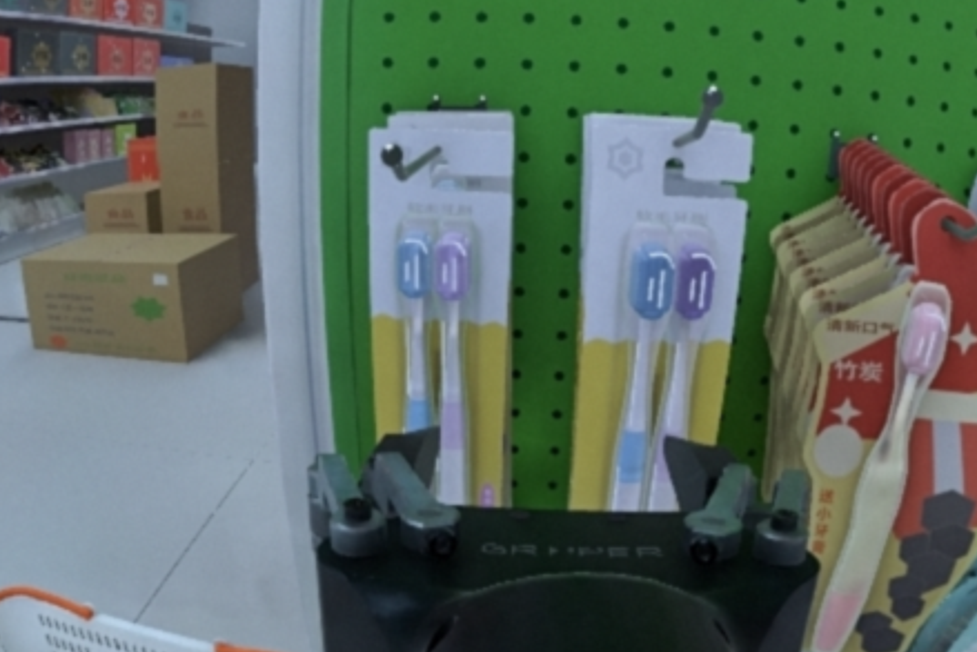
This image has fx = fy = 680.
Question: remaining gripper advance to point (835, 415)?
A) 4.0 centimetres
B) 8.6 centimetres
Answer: A) 4.0 centimetres

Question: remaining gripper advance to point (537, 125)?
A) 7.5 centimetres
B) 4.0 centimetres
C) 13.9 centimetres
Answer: C) 13.9 centimetres

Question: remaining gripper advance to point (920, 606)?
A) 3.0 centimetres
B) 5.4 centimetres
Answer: A) 3.0 centimetres

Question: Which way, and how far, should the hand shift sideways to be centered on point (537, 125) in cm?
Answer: 0.4 centimetres left

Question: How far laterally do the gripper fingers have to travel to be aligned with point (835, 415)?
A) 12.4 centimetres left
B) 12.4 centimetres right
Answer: B) 12.4 centimetres right

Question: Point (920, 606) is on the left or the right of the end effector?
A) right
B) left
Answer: A) right

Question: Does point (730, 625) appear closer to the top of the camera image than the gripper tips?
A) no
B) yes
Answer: A) no

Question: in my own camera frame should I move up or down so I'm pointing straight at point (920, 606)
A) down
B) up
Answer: A) down

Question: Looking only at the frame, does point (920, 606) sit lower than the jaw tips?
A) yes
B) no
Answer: A) yes

